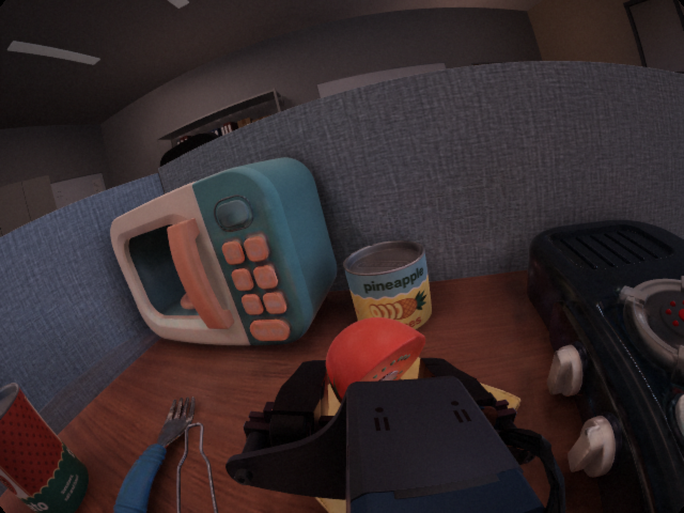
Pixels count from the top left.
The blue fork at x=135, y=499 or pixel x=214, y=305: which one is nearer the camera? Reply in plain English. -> Between the blue fork at x=135, y=499 and pixel x=214, y=305, the lens is nearest to the blue fork at x=135, y=499.
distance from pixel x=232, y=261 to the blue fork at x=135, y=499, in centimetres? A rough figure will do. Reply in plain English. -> The distance of pixel x=232, y=261 from the blue fork at x=135, y=499 is about 18 cm.
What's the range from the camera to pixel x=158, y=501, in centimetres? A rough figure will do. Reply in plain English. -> The range from the camera to pixel x=158, y=501 is 10 cm.
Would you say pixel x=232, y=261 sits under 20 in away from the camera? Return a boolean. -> true
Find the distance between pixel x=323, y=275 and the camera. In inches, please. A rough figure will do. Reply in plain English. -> Pixel x=323, y=275 is at a depth of 10 in.
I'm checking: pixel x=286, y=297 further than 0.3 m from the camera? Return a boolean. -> false
